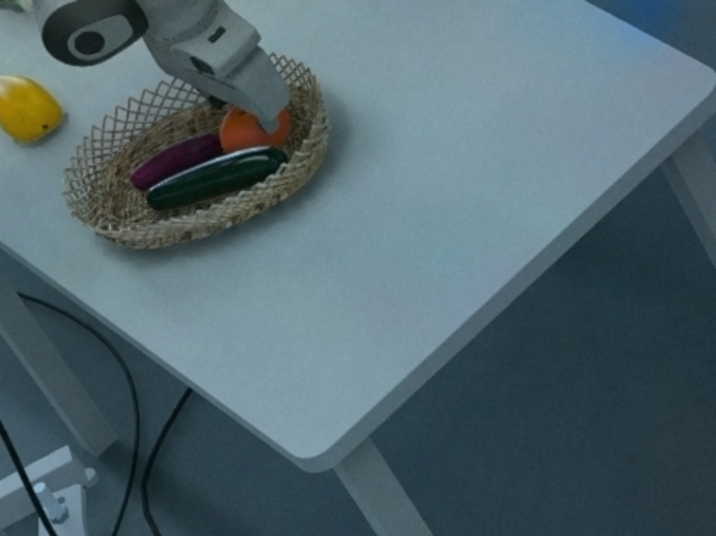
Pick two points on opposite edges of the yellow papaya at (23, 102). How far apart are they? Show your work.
Real size ≈ 6.8 cm
Endpoints: (0, 126), (41, 84)
Apparent size = sqrt((41 - 0)^2 + (126 - 84)^2) = 59 px
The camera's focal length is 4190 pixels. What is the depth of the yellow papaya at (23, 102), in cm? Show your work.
Distance from the camera = focal length * real size / apparent size = 4190 * 6.8 / 59 = 482.9 cm
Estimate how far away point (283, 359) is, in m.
4.31
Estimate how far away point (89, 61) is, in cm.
436.6
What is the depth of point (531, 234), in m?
4.26
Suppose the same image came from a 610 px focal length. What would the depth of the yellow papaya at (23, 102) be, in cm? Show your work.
Distance from the camera = focal length * real size / apparent size = 610 * 6.8 / 59 = 70.3 cm
